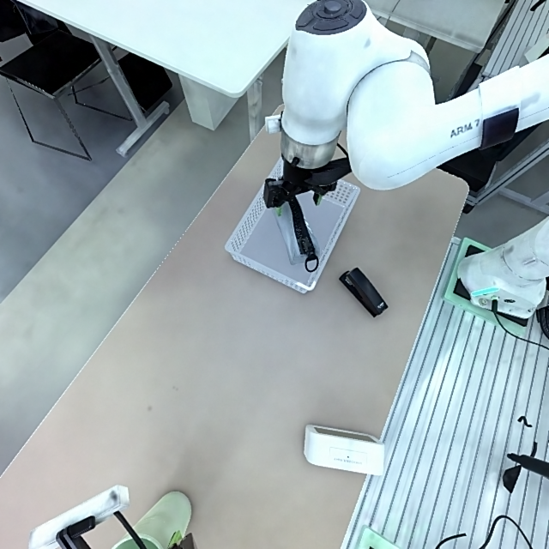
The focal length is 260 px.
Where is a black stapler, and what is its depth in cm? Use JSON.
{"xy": [367, 299], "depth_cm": 58.6}
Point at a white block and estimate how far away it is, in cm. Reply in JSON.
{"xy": [325, 448], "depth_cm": 46.2}
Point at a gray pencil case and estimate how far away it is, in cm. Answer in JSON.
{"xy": [292, 234], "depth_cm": 57.4}
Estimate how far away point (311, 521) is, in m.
0.485
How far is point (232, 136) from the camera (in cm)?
190.3
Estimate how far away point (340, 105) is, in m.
0.319
